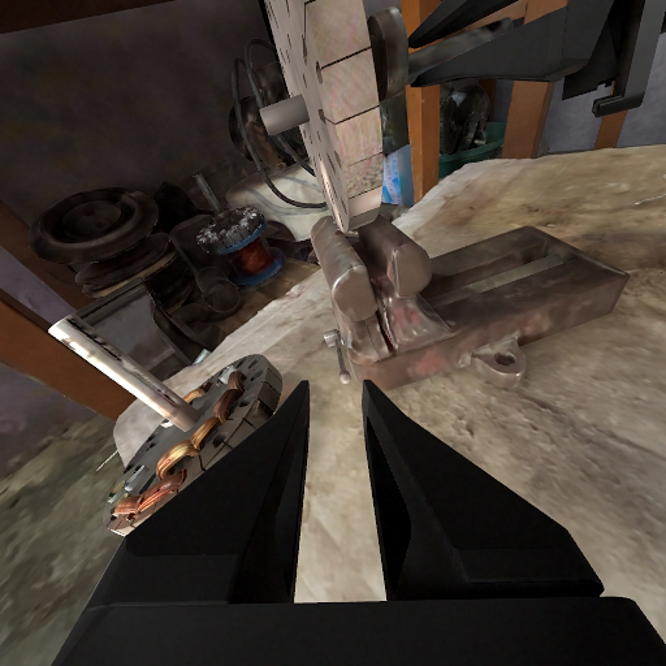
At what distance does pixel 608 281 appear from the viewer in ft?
0.71

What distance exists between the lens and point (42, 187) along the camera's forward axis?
2.009 ft

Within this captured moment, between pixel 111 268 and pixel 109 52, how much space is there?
0.49m

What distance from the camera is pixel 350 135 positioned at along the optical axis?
0.11 metres

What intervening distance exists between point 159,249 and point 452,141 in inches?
35.74

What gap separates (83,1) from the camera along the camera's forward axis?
50.1cm

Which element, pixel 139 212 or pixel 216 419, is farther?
pixel 139 212

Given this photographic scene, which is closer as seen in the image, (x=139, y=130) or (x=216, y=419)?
(x=216, y=419)

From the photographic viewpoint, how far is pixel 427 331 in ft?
0.70

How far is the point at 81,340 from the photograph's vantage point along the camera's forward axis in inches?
6.78

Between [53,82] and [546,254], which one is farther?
[53,82]

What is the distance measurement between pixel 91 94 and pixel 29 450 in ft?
3.11

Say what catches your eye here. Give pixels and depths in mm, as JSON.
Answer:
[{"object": "stator", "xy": [344, 126], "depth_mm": 109}, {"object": "round housing", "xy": [90, 236], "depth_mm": 538}, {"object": "wire spool", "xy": [251, 256], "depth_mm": 611}]

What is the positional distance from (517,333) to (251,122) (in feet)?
2.14

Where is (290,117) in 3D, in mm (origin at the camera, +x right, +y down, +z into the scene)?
(-24, -125, 157)

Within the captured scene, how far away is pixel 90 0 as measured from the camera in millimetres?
505

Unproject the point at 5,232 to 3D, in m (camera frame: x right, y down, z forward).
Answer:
(-0.657, -0.202, 0.547)

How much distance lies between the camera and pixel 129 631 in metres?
0.03
